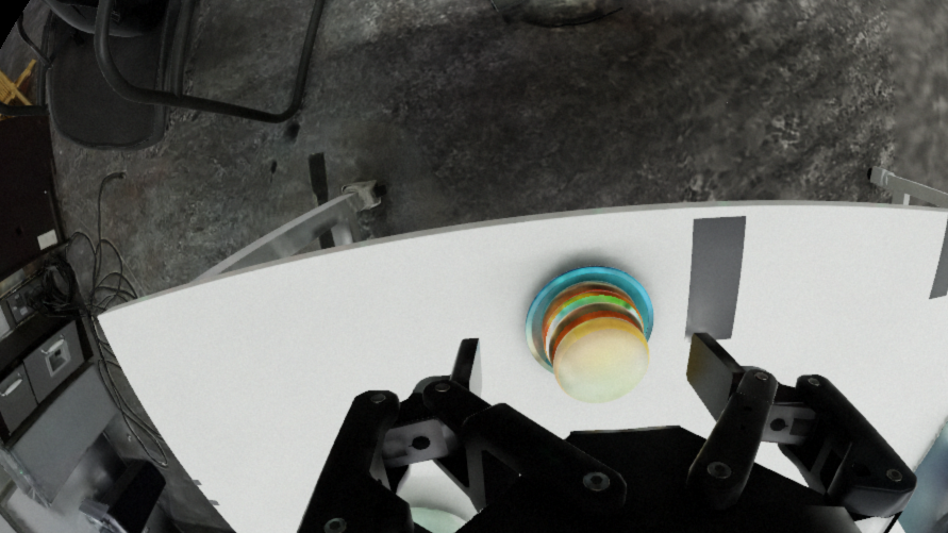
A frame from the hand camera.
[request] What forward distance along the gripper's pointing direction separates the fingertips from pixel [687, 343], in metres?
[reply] about 0.136 m
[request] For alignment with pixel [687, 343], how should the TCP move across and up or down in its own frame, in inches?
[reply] right: 4.4 in, down: 2.4 in
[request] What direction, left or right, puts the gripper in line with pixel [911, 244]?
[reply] right
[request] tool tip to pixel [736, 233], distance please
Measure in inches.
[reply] about 7.4 in
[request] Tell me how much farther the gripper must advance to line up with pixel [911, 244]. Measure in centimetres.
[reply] about 13.4 cm
